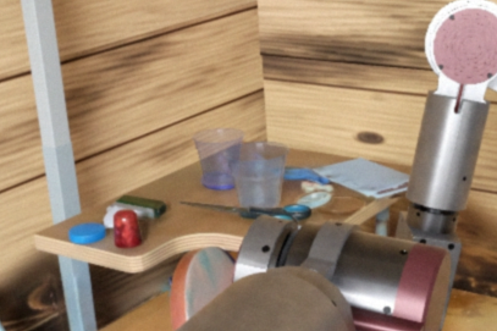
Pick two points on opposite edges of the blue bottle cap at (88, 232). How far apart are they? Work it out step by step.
Actual span ≈ 4.1 cm
Opposite edges: (69, 235), (106, 231)
Span in the image = √((106 − 69)² + (235 − 231)²) = 37 px
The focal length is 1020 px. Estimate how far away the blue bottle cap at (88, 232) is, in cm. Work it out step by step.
Depth = focal length × actual span ÷ span in the image = 1020 × 4.1 ÷ 37 = 113.0 cm
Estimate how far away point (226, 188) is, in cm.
127.6
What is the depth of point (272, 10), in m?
1.55
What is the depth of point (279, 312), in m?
0.43
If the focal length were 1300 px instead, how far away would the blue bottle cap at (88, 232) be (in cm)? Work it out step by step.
Depth = focal length × actual span ÷ span in the image = 1300 × 4.1 ÷ 37 = 144.1 cm
